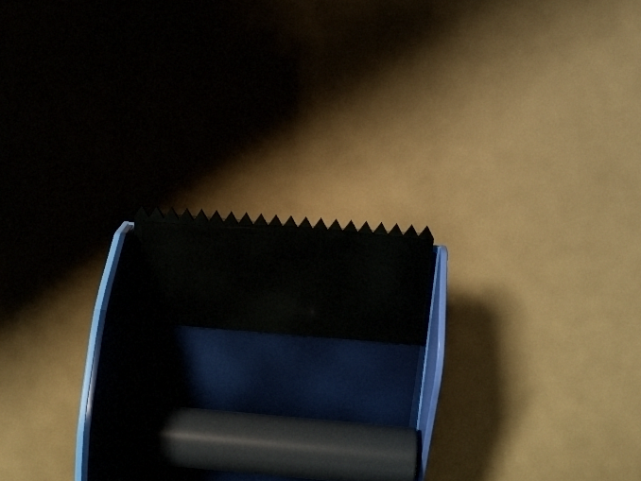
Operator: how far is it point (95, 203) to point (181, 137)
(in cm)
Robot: 2.4
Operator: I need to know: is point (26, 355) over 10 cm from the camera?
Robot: yes
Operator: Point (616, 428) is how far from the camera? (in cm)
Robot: 21.1
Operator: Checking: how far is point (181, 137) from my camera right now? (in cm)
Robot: 20.4
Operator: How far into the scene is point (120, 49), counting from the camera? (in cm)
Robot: 20.1
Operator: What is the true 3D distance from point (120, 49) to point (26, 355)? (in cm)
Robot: 7.1
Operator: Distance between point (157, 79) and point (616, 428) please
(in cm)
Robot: 12.1
